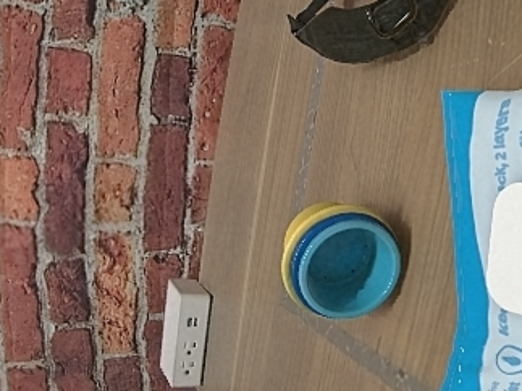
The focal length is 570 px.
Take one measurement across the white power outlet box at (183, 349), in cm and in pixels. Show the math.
True span ≈ 15.3 cm
Edges: (180, 387), (191, 279)
Span in pixels = sqrt((191 - 180)^2 + (387 - 279)^2) = 109 px
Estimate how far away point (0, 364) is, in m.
0.666
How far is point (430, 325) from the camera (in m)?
0.380
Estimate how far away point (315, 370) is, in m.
0.503
